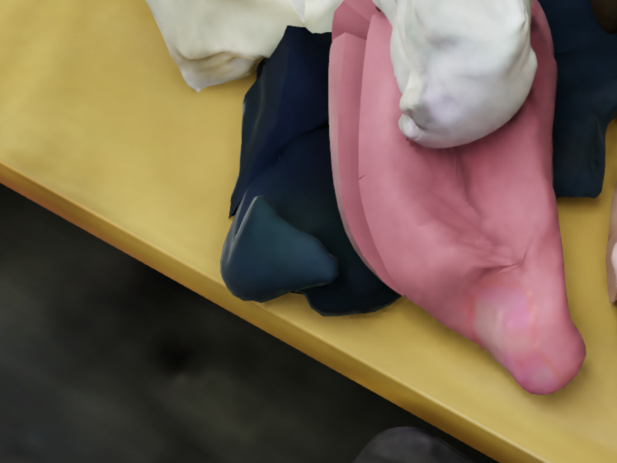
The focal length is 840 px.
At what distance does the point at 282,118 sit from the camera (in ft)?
1.29

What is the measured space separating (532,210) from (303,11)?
15.8 centimetres

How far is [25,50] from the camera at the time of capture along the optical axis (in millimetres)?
495

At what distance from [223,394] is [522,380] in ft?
2.87

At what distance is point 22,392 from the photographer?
1189 mm

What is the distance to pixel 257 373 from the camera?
1186 millimetres

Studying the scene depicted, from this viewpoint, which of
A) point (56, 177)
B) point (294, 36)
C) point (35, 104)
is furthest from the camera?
point (35, 104)

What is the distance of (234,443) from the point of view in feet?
3.71

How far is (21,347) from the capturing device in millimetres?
1228

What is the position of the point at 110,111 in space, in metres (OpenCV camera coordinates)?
(-0.109, -0.066, 0.465)

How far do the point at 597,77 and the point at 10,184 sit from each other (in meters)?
0.32

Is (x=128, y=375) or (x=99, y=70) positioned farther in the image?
(x=128, y=375)

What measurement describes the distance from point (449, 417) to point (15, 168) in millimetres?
258

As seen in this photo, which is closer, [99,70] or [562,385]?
[562,385]

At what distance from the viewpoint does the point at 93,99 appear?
471 millimetres

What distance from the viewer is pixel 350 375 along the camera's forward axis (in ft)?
1.30

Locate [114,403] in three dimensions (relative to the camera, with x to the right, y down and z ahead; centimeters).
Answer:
(-27.0, 23.9, 117.3)

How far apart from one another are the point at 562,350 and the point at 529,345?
0.01m

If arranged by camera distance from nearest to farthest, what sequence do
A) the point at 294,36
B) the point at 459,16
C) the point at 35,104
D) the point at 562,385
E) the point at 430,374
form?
1. the point at 459,16
2. the point at 562,385
3. the point at 430,374
4. the point at 294,36
5. the point at 35,104

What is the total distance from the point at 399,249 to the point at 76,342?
3.243 feet

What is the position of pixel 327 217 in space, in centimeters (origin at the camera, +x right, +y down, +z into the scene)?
(0.9, -0.6, 37.5)

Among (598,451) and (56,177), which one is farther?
(56,177)

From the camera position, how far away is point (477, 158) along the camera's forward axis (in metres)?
0.35
